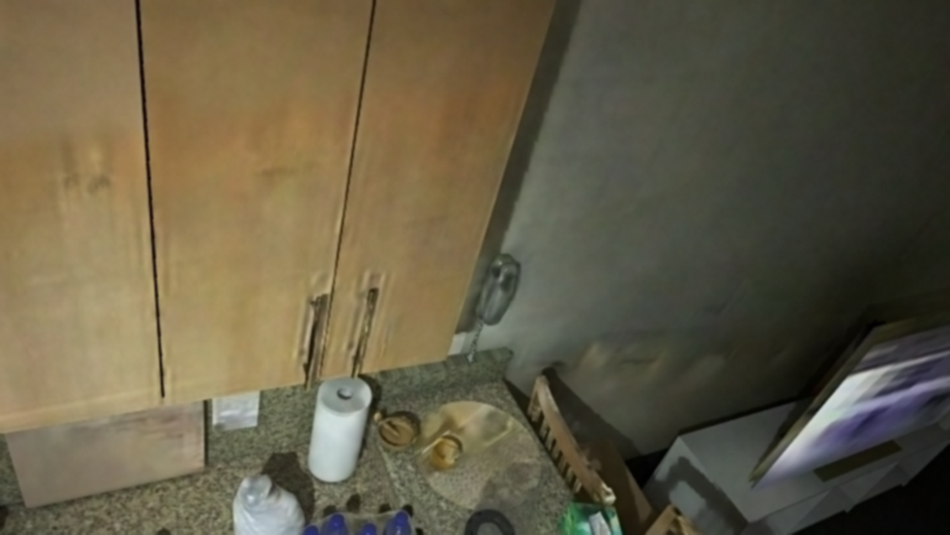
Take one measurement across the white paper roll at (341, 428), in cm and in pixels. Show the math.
Physical size: about 13.4 cm
Edges: (313, 422), (363, 434)
Apparent size = sqrt((363 - 313)^2 + (434 - 422)^2) = 51 px
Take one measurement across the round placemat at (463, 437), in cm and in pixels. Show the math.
Physical size: about 25.9 cm
Edges: (441, 406), (491, 475)
Apparent size = sqrt((491 - 441)^2 + (475 - 406)^2) = 85 px
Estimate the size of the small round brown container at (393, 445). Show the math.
Physical size: about 9.6 cm
Edges: (383, 445), (409, 419)
Apparent size = sqrt((409 - 383)^2 + (445 - 419)^2) = 37 px
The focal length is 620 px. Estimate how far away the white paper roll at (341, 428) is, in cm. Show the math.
Distance from the camera = focal length * physical size / apparent size = 620 * 13.4 / 51 = 162.9 cm
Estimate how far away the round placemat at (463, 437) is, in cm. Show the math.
Distance from the camera = focal length * physical size / apparent size = 620 * 25.9 / 85 = 188.9 cm
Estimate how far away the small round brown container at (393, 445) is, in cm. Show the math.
Distance from the camera = focal length * physical size / apparent size = 620 * 9.6 / 37 = 160.9 cm
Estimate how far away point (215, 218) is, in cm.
89.3
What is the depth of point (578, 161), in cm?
161.3
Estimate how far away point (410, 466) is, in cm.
165.8
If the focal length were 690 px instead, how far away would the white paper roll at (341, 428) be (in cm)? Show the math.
Distance from the camera = focal length * physical size / apparent size = 690 * 13.4 / 51 = 181.3 cm
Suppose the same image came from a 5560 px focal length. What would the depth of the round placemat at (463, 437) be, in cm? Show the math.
Distance from the camera = focal length * physical size / apparent size = 5560 * 25.9 / 85 = 1694.2 cm
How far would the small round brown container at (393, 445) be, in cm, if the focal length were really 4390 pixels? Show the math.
Distance from the camera = focal length * physical size / apparent size = 4390 * 9.6 / 37 = 1139.0 cm
